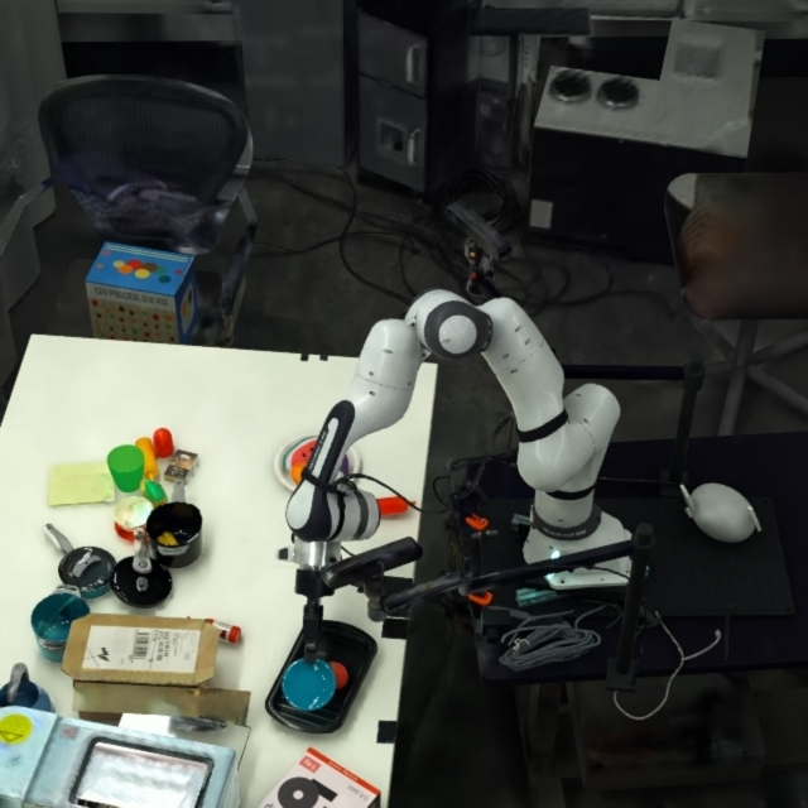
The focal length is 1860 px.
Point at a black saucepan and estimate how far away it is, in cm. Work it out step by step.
Pixel: (188, 543)
Opposite edges: (146, 529), (201, 519)
Size in the image = √((201 − 146)² + (529 − 519)²) = 56 px
Real size ≈ 11.1 cm
Distance from the camera = focal length × real size / size in the image = 1860 × 11.1 / 56 = 368.7 cm
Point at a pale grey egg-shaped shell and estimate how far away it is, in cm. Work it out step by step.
Pixel: (710, 510)
Opposite edges: (696, 487), (747, 537)
Size in the image = √((747 − 696)² + (537 − 487)²) = 71 px
Real size ≈ 14.4 cm
Distance from the camera = focal length × real size / size in the image = 1860 × 14.4 / 71 = 377.2 cm
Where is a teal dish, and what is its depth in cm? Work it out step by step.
Pixel: (303, 679)
Opposite edges: (281, 684), (335, 684)
Size in the image = 335 − 281 = 54 px
Real size ≈ 10.0 cm
Distance from the camera = focal length × real size / size in the image = 1860 × 10.0 / 54 = 344.4 cm
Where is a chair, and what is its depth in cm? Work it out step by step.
Pixel: (750, 250)
Opposite edges: (736, 173), (736, 422)
Size in the image = 422 − 173 = 249 px
Real size ≈ 67.2 cm
Distance from the camera = focal length × real size / size in the image = 1860 × 67.2 / 249 = 502.0 cm
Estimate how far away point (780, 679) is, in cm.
447.5
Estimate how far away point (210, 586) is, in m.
3.676
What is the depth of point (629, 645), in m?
3.474
